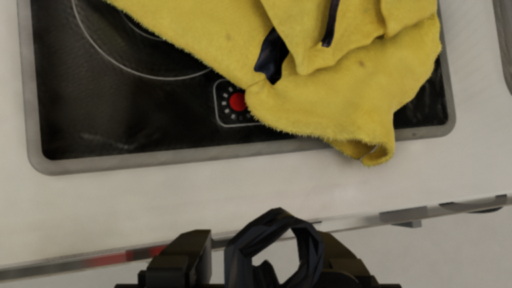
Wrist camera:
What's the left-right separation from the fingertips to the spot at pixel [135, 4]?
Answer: 7 centimetres left
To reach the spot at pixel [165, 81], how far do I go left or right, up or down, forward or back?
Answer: 5 centimetres left / 8 centimetres up / 9 centimetres forward
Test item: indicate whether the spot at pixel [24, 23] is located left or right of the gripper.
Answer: left
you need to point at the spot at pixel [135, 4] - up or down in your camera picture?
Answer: up
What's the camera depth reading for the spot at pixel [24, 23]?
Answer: around 27 centimetres
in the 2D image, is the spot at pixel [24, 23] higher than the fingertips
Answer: yes
